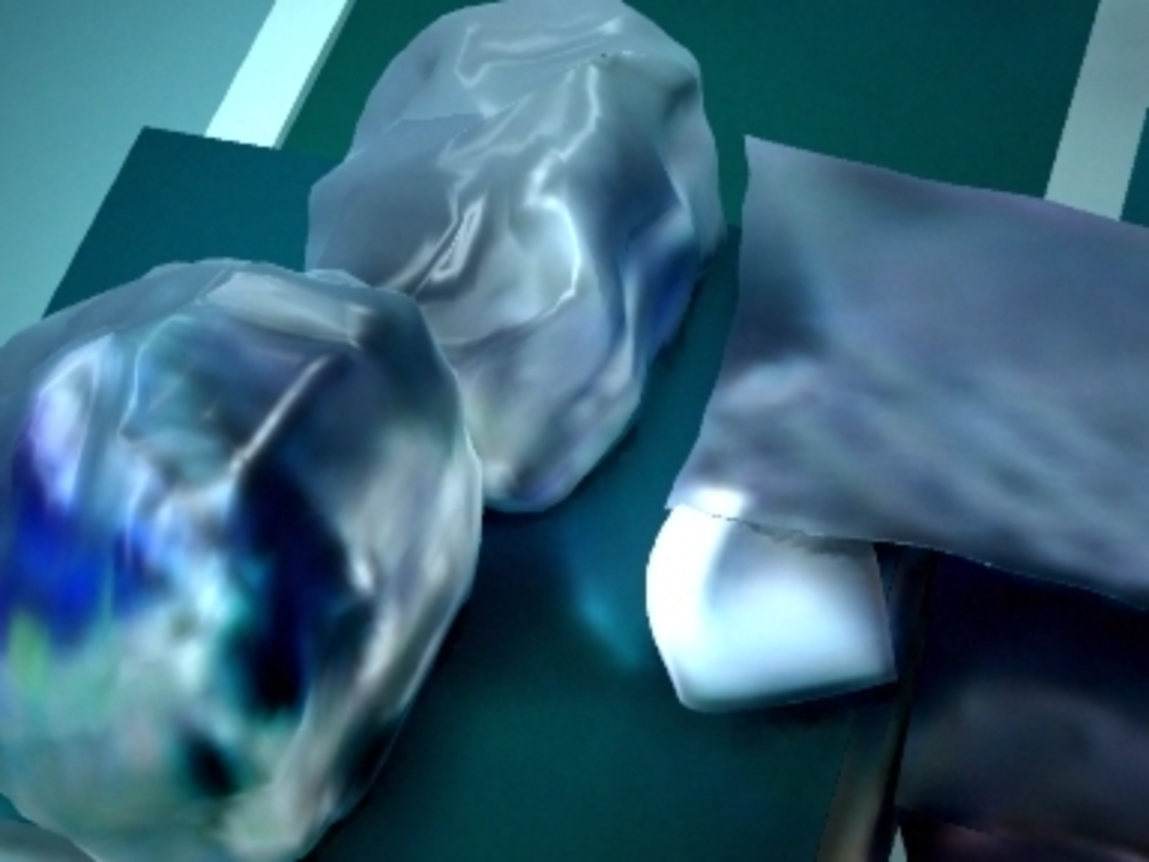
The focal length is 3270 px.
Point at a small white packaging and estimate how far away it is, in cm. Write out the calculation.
Pixel: (776, 645)
Edges: (649, 618), (882, 582)
Size in the image = √((882 - 649)² + (618 - 582)²) = 236 px
True size ≈ 8.8 cm
Distance from the camera = focal length × true size / size in the image = 3270 × 8.8 / 236 = 121.9 cm
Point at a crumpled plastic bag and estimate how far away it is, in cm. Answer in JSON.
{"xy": [139, 552], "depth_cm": 110.6}
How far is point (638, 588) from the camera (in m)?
1.208
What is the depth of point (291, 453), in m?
1.122
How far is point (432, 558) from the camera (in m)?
1.173
